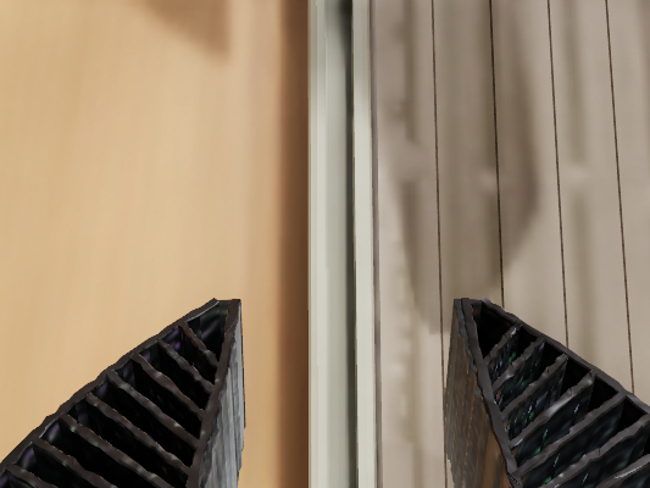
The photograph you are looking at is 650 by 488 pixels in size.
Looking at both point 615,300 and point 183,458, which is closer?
point 183,458

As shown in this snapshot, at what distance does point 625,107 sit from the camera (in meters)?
0.133

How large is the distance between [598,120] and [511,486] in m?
0.082

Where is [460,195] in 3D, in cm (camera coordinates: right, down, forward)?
(2.5, -0.9, 13.0)

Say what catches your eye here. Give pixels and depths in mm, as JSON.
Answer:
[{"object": "long grey strip", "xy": [342, 398], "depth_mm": 129}]

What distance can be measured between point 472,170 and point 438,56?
0.89 inches

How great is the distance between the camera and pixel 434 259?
5.06 inches

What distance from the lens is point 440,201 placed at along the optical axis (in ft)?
0.427

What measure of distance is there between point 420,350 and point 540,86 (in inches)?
2.13

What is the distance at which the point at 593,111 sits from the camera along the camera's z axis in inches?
5.24

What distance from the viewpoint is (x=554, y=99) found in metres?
0.134

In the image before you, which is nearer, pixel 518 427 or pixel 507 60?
pixel 518 427

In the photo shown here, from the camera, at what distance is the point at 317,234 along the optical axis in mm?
126

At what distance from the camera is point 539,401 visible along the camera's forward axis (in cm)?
8.9

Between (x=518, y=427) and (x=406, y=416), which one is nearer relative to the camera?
(x=518, y=427)

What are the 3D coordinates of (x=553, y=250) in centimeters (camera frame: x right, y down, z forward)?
(4.1, 0.1, 12.9)

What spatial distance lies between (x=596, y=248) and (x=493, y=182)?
0.022 meters

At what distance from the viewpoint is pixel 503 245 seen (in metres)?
0.129
